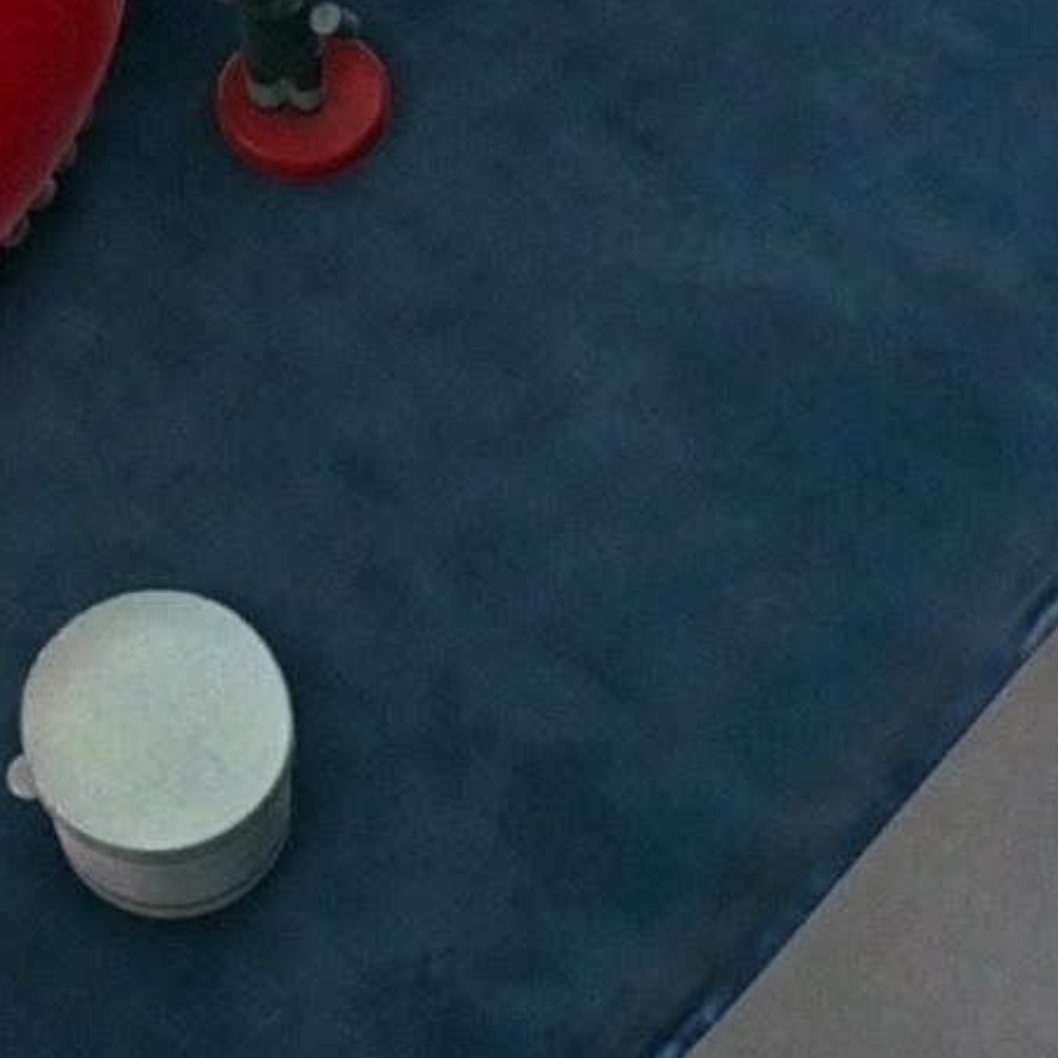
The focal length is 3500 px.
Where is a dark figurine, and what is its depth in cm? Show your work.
Position in the image: (268, 93)
Opposite edges: (231, 59), (368, 48)
Size in pixels = sqrt((368 - 231)^2 + (59 - 48)^2) = 137 px
Actual size: about 3.2 cm
Depth = focal length * actual size / size in pixels = 3500 * 3.2 / 137 = 81.8 cm
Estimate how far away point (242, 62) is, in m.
0.822
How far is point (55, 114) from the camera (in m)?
0.752
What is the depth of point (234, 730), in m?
0.711
